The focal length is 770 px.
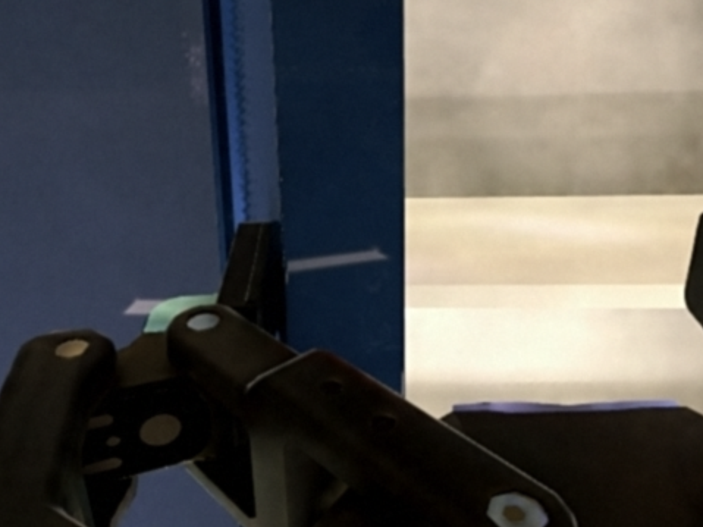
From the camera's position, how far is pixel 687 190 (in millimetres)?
913

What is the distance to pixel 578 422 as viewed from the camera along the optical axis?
0.325 ft

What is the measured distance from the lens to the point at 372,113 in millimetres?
125

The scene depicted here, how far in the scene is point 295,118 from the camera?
0.123 metres

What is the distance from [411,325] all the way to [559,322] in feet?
0.596

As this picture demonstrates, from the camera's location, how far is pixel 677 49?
868 millimetres

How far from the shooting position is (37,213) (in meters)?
0.574

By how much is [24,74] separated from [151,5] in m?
0.107

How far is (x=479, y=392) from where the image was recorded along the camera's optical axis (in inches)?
39.26

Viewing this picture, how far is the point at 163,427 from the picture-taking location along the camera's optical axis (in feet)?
0.371

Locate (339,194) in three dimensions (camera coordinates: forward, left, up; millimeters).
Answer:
(127, 2, 11)

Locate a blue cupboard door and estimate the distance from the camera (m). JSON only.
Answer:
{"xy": [294, 168], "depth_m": 0.125}

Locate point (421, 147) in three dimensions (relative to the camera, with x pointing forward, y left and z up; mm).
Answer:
(910, -81, 136)
